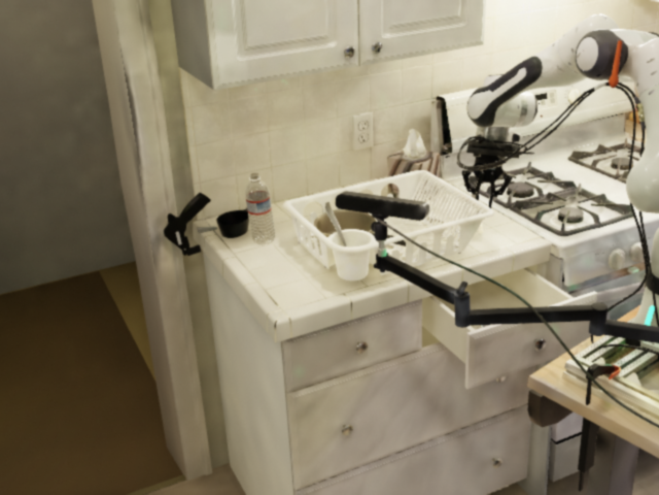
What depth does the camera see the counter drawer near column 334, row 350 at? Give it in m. The counter drawer near column 334, row 350 sits about 1.97 m away.
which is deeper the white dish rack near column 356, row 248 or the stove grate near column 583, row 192 The stove grate is the more distant one.
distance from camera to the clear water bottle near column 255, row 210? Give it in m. Roughly 2.14 m from the viewpoint.
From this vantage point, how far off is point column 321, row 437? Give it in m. About 2.06 m.
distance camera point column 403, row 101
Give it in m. I'd say 2.51 m.
